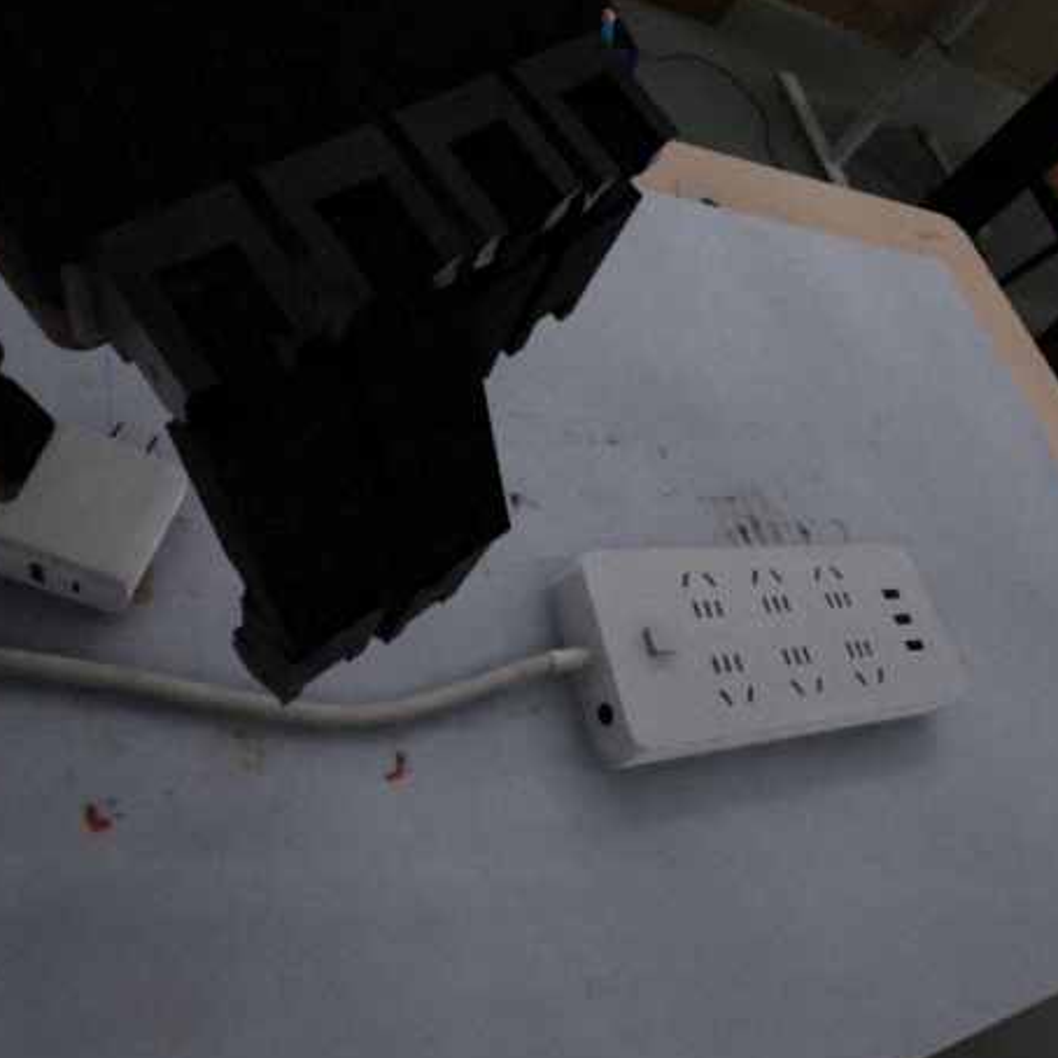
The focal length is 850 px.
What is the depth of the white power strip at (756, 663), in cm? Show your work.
True size: about 8.8 cm
Endpoints: (736, 547), (770, 740)
Size in the image = sqrt((770 - 736)^2 + (740 - 547)^2) = 196 px
Distance from the camera = focal length * true size / size in the image = 850 * 8.8 / 196 = 38.2 cm
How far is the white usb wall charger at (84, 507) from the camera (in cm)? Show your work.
True size: about 5.4 cm
Endpoints: (42, 589), (118, 443)
Size in the image = sqrt((118 - 42)^2 + (589 - 443)^2) = 165 px
Distance from the camera = focal length * true size / size in the image = 850 * 5.4 / 165 = 27.8 cm
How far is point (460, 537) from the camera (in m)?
0.194
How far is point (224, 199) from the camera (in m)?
0.135
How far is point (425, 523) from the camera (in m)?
0.175
